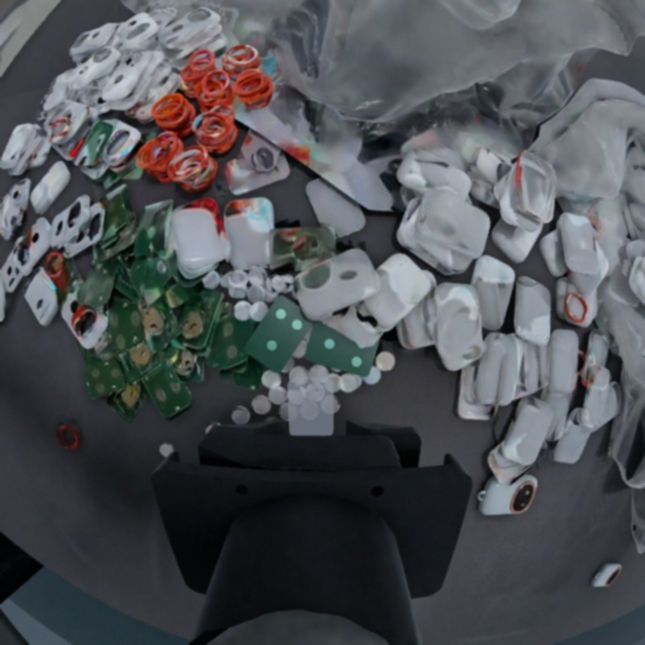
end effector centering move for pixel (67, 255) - 21.3 centimetres to the left; 11.8 centimetres up.
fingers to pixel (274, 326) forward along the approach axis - 3.4 centimetres.
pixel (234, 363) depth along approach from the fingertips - 3.2 centimetres.
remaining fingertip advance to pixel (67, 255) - 3.8 centimetres.
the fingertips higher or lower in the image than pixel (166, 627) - Higher.
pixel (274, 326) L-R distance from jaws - 2.8 centimetres to the left.
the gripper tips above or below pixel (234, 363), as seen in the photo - Below.
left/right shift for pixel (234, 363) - 5.7 centimetres to the left.
